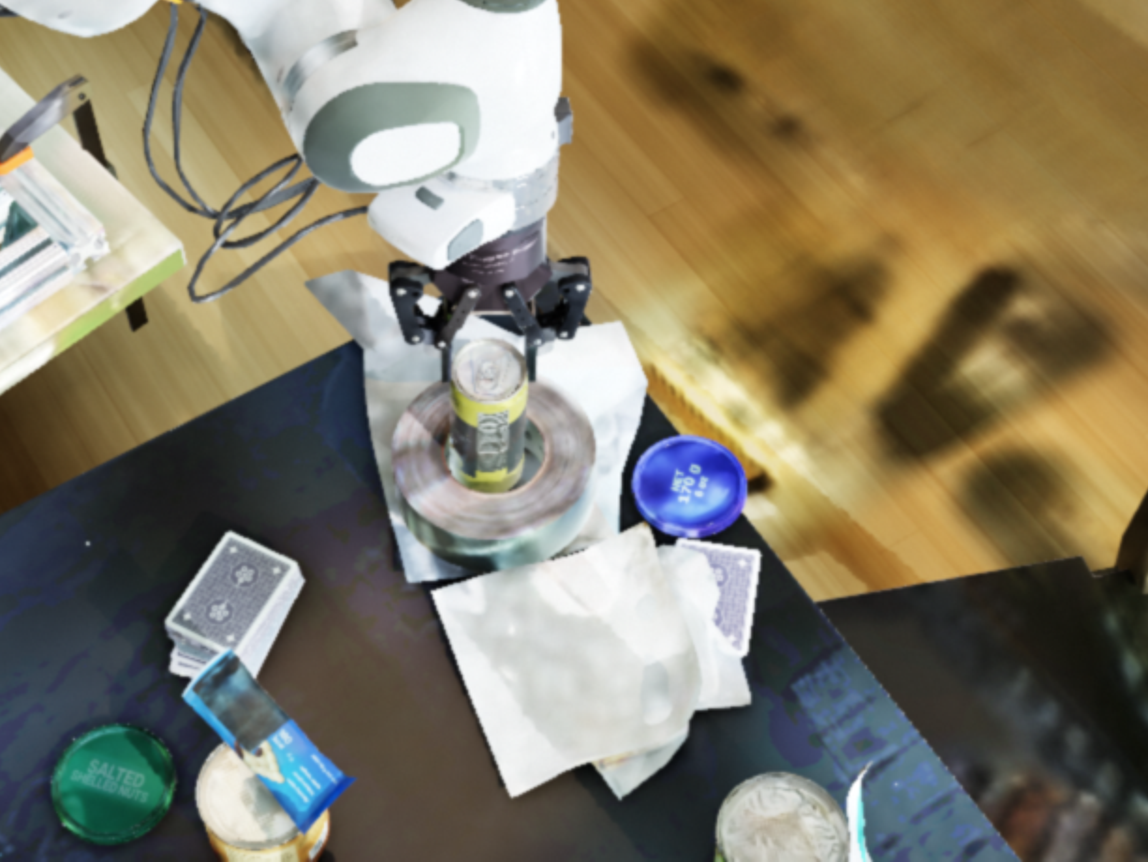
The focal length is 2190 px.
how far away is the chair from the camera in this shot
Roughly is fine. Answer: 181 cm
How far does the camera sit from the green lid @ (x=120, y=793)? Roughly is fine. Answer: 153 cm
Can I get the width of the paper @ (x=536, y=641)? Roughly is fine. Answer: 16 cm
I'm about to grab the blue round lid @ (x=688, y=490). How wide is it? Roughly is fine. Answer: 9 cm
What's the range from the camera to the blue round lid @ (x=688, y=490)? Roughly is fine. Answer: 165 cm
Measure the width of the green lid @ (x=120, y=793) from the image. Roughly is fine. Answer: 9 cm
